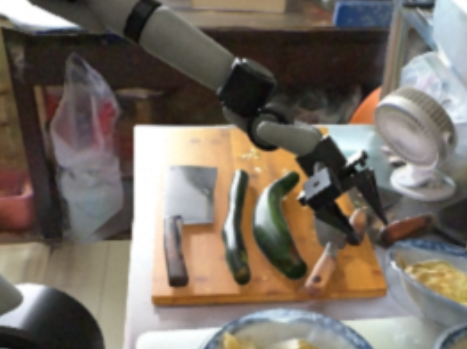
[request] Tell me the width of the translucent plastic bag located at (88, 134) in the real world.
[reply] 0.19 meters.
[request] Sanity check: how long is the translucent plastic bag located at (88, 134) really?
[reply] 0.56 meters.
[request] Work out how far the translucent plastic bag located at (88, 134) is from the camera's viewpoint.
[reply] 1.96 meters.
